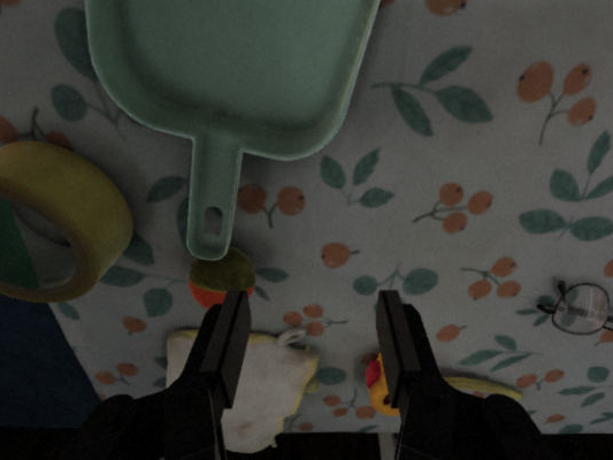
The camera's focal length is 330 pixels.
Give the depth of pixel x=271, y=28 relative to the camera. approximately 7.0 inches
Between the yellow tape roll at pixel x=14, y=247 and pixel x=50, y=321, what's closest to the camera? the yellow tape roll at pixel x=14, y=247
How far is pixel x=175, y=124 from where the picture was taken? approximately 7.4 inches
Which one's further back, pixel x=598, y=93 or pixel x=476, y=435? pixel x=598, y=93
What's the straight distance from the yellow tape roll at pixel x=14, y=247 over to pixel x=476, y=435? approximately 12.1 inches
Tell me how far into the scene pixel x=522, y=458 sits, measured from the camera. approximately 3.0 inches
